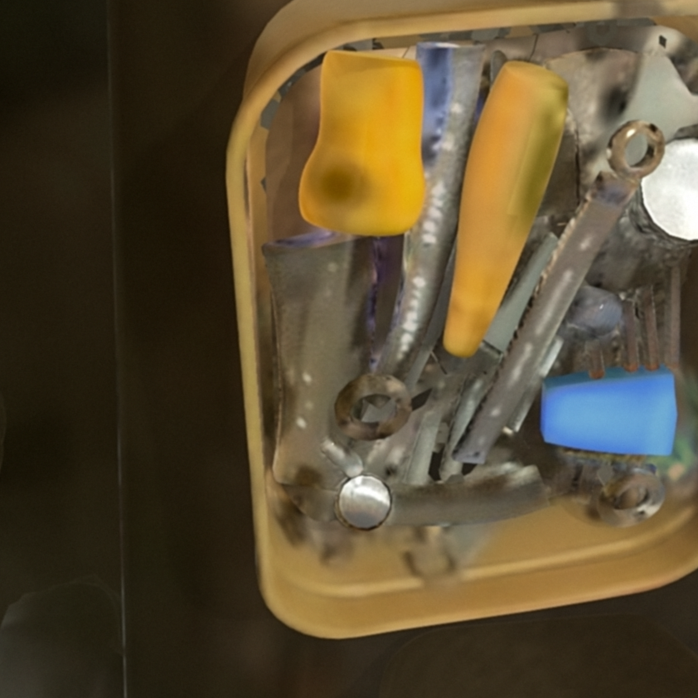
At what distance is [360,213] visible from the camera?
0.881 feet

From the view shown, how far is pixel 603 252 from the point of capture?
12.76 inches

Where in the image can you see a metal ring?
(391,383)

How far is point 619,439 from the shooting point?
0.346m

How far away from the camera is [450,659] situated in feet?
1.310

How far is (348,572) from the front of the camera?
34.7 cm

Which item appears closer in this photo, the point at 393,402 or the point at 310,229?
the point at 310,229

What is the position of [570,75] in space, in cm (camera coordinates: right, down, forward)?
(5.5, -6.7, 28.2)

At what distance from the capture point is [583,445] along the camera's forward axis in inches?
13.55

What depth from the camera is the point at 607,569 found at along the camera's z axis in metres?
0.354

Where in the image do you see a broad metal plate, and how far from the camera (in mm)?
(325,290), 301 mm

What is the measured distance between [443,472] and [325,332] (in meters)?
0.069

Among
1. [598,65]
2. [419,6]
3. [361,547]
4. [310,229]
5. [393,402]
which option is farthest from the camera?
[361,547]

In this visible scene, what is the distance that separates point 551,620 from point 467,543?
95mm

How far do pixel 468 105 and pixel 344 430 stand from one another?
0.314 ft

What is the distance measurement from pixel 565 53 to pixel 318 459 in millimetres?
130

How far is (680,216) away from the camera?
0.975ft

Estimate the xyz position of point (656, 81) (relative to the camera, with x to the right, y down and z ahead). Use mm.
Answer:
(77, -67, 287)
